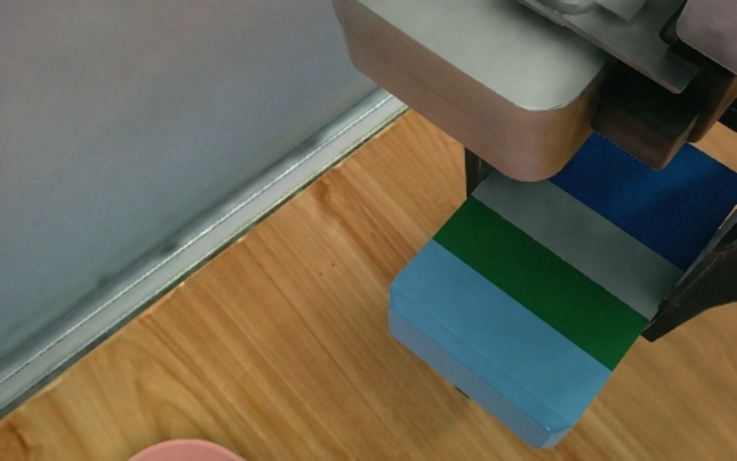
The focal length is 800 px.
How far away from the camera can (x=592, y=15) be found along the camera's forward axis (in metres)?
0.098

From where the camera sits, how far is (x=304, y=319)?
34.4cm

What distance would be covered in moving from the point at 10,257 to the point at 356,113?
0.621ft

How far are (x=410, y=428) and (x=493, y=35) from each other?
0.241m

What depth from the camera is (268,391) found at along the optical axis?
332 mm

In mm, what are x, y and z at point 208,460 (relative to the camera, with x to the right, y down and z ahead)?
(-62, 89, 313)

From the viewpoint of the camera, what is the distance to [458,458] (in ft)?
1.026

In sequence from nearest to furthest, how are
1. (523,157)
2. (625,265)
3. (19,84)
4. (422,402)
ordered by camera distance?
1. (523,157)
2. (625,265)
3. (19,84)
4. (422,402)

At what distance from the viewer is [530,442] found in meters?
0.240

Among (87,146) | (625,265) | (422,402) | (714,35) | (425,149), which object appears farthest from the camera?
(425,149)

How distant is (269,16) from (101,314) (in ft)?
0.517

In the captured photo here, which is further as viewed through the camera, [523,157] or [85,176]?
[85,176]

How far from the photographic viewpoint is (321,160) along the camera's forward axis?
15.63 inches

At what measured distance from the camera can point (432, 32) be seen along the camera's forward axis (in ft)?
0.340

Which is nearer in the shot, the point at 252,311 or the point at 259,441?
the point at 259,441

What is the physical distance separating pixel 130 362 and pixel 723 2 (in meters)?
0.306

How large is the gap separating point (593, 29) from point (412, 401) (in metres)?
0.245

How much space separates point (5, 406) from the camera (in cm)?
36.2

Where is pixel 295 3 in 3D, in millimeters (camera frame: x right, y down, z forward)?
(-33, -103, 366)

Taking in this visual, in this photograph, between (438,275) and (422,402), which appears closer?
(438,275)

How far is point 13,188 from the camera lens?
33.5 centimetres

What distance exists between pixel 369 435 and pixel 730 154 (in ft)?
0.658

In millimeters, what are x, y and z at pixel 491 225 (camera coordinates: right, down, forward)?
(37, -2, 242)
